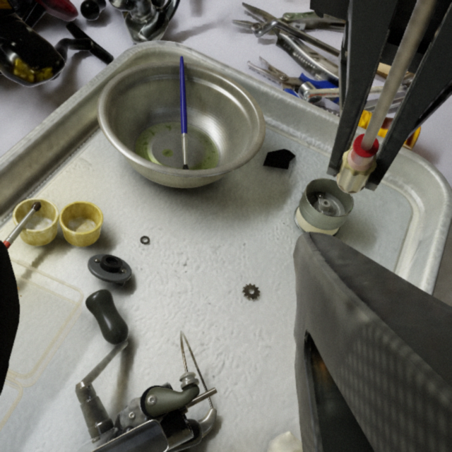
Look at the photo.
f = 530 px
### Q: lateral offset of the black drag knob at pixel (112,270) from the end effector's fingertips. Answer in mm.
left: 66 mm

### hmm, the yellow handled screwdriver at pixel (368,141)... left of my hand or right?
right

### Operator question: how far should I jog the arm left/right and up/down to center on pixel (446,280)? Answer in mm.
right: 191 mm and down: 216 mm

### Should you shift left or right to be lined up with pixel (49,174)?
left

